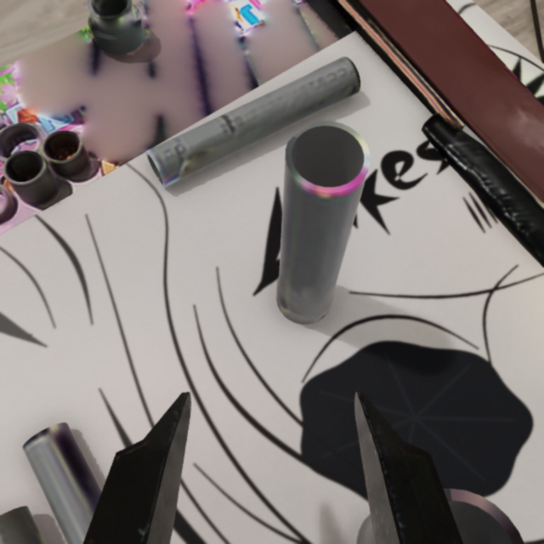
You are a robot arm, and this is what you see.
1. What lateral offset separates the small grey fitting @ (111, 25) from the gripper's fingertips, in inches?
Looks like 3.6 inches left.
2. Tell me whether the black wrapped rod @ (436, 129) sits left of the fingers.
No
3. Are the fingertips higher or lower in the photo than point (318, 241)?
The fingertips are lower in the photo.
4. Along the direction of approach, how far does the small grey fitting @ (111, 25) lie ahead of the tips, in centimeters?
Around 21.4 centimeters to go.
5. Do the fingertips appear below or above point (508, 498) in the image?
The fingertips appear above point (508, 498) in the image.
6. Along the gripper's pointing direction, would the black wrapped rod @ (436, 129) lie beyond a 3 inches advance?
Yes
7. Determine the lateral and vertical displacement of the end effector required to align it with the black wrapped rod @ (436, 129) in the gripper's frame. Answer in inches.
It's 3.6 inches right and 1.8 inches up in the gripper's frame.
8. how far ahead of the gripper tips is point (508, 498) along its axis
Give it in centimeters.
5.3 centimeters forward.
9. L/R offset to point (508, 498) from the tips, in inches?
It comes to 4.1 inches right.
